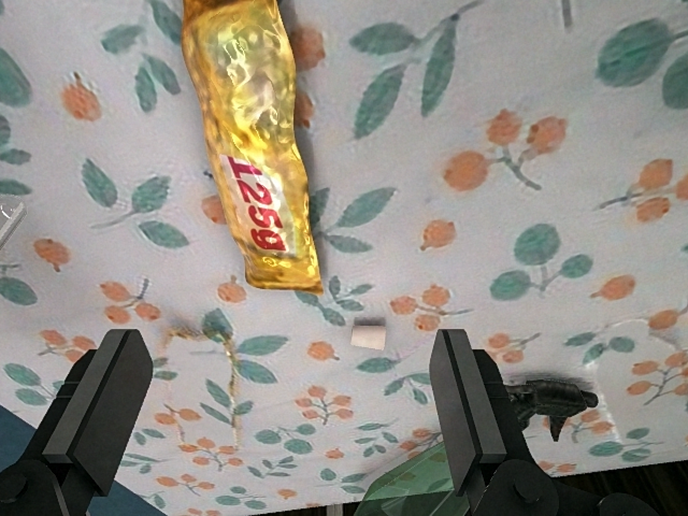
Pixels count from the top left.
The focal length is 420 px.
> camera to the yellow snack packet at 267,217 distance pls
Roughly 24.9cm.
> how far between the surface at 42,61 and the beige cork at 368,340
Roughly 27.8cm.
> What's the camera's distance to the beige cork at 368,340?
Roughly 33.8cm.
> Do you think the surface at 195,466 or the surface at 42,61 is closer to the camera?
The surface at 42,61.
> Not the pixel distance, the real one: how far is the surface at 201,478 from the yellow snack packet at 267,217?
Roughly 44.6cm.
